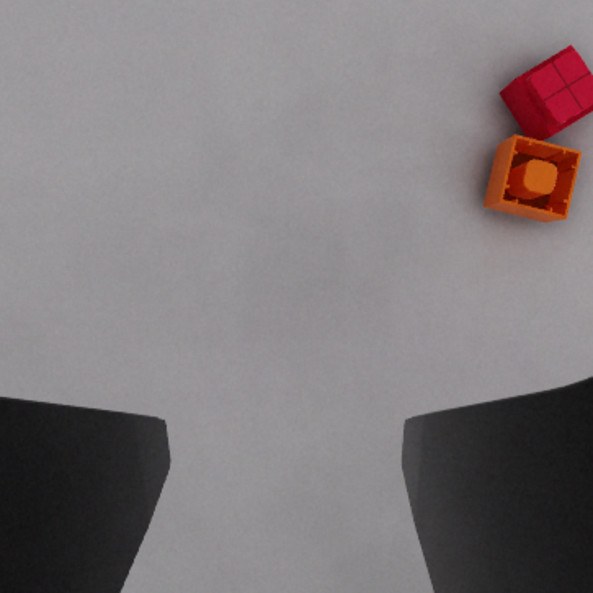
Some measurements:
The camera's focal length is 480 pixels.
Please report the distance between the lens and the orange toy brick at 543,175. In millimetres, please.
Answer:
209 mm
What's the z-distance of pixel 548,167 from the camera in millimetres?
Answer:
209 mm
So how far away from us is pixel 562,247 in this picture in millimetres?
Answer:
235 mm
